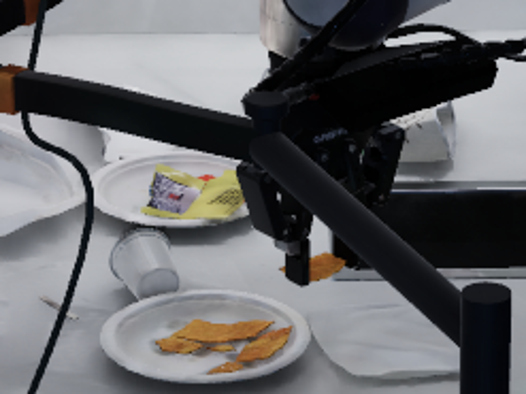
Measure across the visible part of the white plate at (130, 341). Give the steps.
Actual span ≈ 15.3 cm
Edges: (100, 336), (310, 336)
Apparent span = 310 − 100 = 210 px
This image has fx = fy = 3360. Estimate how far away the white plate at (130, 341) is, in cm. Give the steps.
Depth = focal length × actual span ÷ apparent span = 3360 × 15.3 ÷ 210 = 244.8 cm
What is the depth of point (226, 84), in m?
2.95
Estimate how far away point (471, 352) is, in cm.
183.8
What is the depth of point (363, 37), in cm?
217.2
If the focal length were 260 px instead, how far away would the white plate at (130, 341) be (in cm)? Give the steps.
Depth = focal length × actual span ÷ apparent span = 260 × 15.3 ÷ 210 = 18.9 cm
